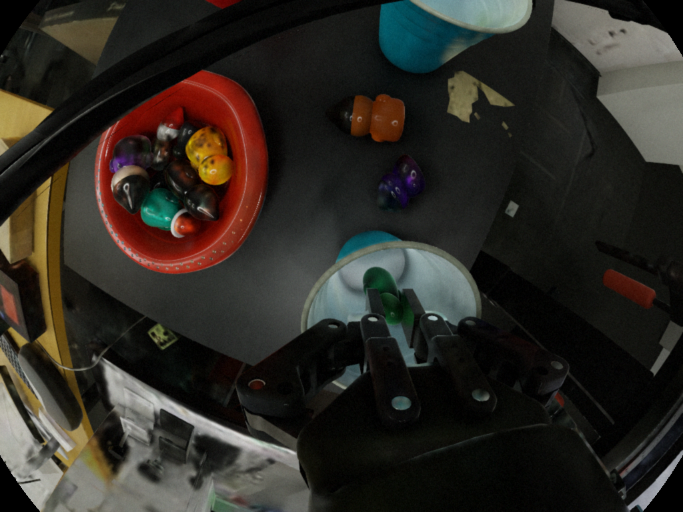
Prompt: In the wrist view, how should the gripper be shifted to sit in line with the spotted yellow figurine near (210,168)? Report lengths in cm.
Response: Left by 12.9 cm, then up by 8.9 cm.

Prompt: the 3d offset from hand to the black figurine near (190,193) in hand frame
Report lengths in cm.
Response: Left by 14.9 cm, then up by 7.1 cm, then forward by 3.9 cm.

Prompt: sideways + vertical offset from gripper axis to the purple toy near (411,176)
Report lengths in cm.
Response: Right by 2.4 cm, then up by 7.9 cm.

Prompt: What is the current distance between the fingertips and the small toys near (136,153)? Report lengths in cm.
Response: Around 22.8 cm.

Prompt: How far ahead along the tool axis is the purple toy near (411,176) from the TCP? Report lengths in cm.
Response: Around 5.5 cm.

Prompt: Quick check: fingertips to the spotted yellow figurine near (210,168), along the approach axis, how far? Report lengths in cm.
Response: Around 3.9 cm.

